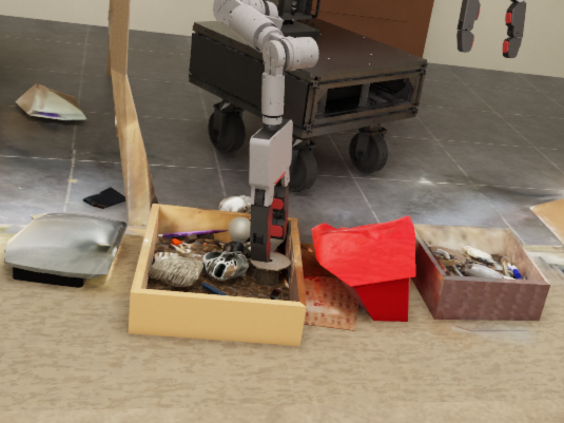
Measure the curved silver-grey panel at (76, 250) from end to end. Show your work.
True span ≈ 24.4 cm
Edges: (7, 241), (115, 255)
Span in the image = √((115 − 7)² + (255 − 241)²) = 109 px
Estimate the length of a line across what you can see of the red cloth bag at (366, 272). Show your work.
True span ≈ 23.2 cm
Edges: (363, 225), (370, 317)
Span in the image = √((370 − 363)² + (317 − 225)²) = 92 px
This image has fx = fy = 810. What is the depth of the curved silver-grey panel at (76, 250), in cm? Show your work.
Depth = focal length × true span ÷ span in the image = 810 × 24.4 ÷ 109 = 181.3 cm
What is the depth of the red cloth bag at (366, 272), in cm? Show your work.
Depth = focal length × true span ÷ span in the image = 810 × 23.2 ÷ 92 = 204.3 cm
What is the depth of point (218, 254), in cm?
187.4
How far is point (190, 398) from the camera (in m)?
1.53
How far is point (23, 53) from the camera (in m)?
3.16
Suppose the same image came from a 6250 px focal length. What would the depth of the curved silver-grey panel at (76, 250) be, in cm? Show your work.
Depth = focal length × true span ÷ span in the image = 6250 × 24.4 ÷ 109 = 1399.1 cm
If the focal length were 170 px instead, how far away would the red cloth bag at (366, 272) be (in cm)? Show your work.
Depth = focal length × true span ÷ span in the image = 170 × 23.2 ÷ 92 = 42.9 cm
